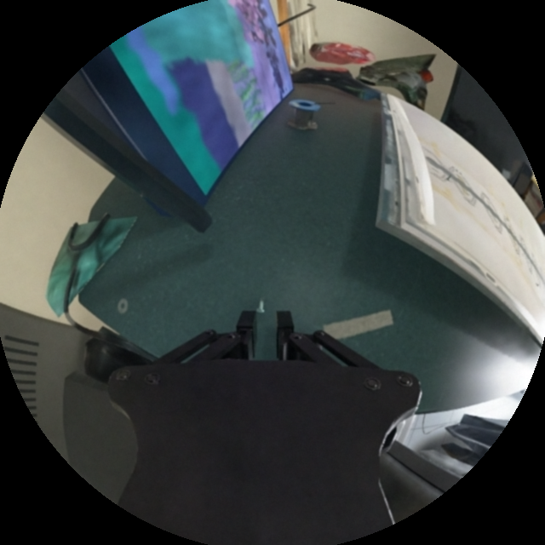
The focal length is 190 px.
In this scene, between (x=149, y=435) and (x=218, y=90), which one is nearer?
(x=149, y=435)

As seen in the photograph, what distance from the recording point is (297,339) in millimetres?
74

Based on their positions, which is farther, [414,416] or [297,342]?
[414,416]

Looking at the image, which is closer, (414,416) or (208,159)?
(208,159)

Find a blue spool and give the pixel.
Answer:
(306, 118)

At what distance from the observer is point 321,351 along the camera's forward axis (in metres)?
0.064

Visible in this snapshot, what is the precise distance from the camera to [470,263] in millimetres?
81

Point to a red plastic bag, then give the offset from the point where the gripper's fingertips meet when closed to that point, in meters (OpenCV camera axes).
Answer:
(316, 58), offset (0.121, -0.603, 0.166)

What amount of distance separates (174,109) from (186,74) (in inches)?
1.57

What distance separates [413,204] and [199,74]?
204 mm

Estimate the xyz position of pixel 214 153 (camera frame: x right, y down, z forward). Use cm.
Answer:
(-5.6, -11.5, 15.6)

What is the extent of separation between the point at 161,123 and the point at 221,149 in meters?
0.079

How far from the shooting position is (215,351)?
0.064 metres

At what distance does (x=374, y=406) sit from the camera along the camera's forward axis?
0.033 meters

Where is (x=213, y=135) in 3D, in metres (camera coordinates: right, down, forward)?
(-0.057, -0.131, 0.146)

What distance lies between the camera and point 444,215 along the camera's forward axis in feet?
0.360

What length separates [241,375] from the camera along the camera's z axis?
48 mm

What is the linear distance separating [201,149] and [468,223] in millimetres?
277

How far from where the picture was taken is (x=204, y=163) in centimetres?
14.8

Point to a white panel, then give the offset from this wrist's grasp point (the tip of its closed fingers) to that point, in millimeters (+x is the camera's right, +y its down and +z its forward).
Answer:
(413, 191), offset (100, -86, -9)
